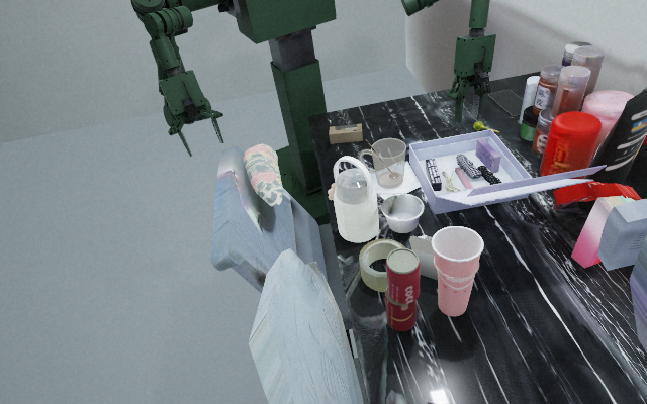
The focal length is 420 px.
Operator: Is it pixel (563, 171) or pixel (456, 147) that's closer to the camera?
1) pixel (563, 171) 2) pixel (456, 147)
Robot: 1)
Operator: Camera distance of the lilac gift box at pixel (514, 178)?
1) 102.3 cm 2) 70.0 cm
Robot: 1)
Operator: Which is at less depth: the cream thermos bottle at pixel (349, 221) or pixel (266, 196)?
1) the cream thermos bottle at pixel (349, 221) 2) pixel (266, 196)
Robot: 1)
Operator: Checking: how far is the lilac gift box at pixel (514, 178) from the cream thermos bottle at pixel (349, 221)?
1) 10.6 cm 2) 44.0 cm 3) 21.6 cm
Robot: 2)
